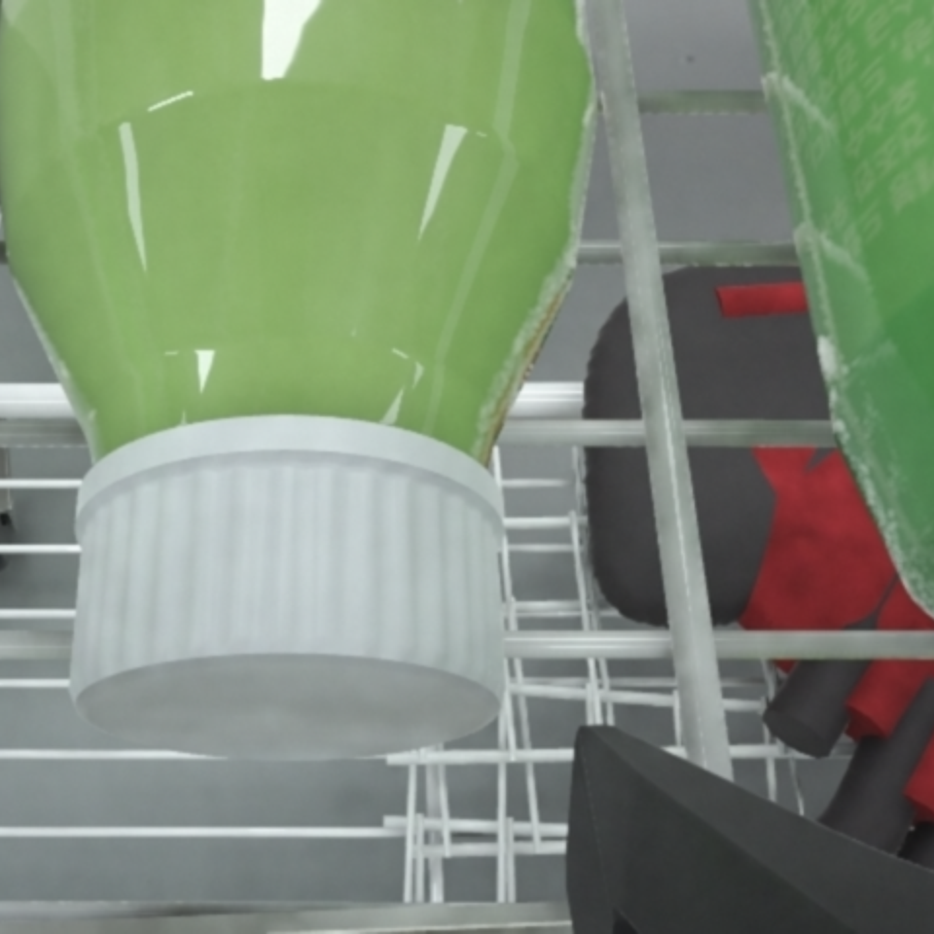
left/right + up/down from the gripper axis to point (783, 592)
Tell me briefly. It's 14.1 centimetres right and 10.2 centimetres down.
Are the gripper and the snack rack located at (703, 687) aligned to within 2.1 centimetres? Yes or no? No
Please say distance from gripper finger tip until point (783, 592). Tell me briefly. The gap is 30.3 centimetres.
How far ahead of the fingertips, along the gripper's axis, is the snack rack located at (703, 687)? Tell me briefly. The snack rack located at (703, 687): 2.1 centimetres.
